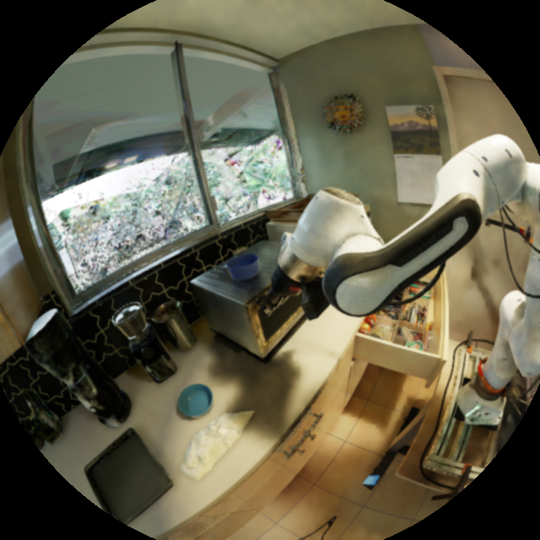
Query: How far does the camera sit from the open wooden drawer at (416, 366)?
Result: 58.2 cm
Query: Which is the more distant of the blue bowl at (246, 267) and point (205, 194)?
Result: point (205, 194)
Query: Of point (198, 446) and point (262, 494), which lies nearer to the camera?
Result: point (198, 446)
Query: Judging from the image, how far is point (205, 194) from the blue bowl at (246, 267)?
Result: 52.6 cm
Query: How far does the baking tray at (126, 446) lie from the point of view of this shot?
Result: 33.6 cm
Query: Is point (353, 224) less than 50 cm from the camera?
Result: yes
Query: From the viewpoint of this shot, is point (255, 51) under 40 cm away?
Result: no
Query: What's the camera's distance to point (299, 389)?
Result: 51.3 cm
